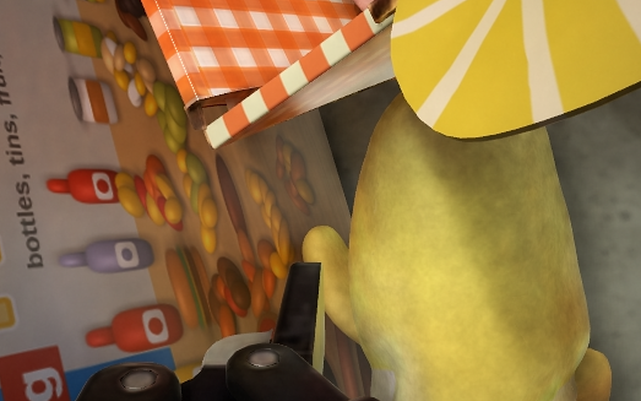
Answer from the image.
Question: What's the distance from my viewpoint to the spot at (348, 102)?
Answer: 25.8 cm

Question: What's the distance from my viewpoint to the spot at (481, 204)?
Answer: 18.0 cm

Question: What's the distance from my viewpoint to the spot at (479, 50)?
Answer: 11.7 cm

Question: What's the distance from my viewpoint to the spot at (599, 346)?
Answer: 21.4 cm

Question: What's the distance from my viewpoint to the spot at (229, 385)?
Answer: 11.8 cm

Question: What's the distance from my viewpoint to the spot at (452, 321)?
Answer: 17.8 cm

